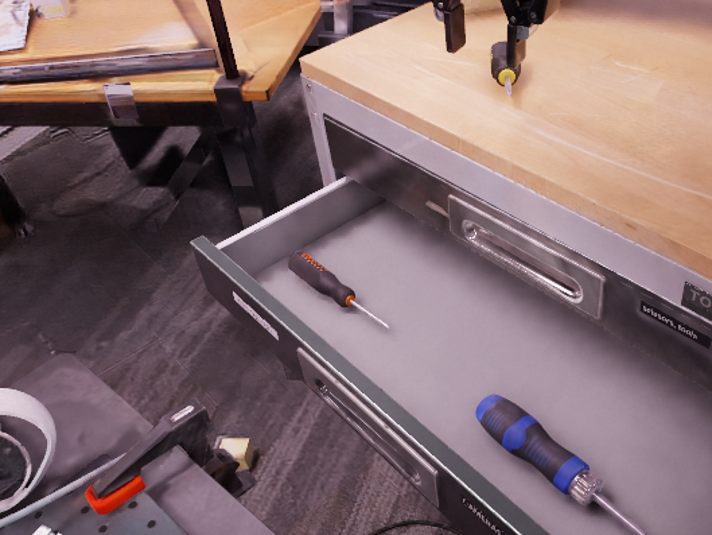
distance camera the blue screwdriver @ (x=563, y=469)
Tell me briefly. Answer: About 0.62 metres from the camera.
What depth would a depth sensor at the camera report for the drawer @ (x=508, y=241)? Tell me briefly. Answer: The depth is 0.72 metres.
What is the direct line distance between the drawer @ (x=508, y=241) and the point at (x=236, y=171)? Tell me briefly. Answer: It comes to 0.73 metres.
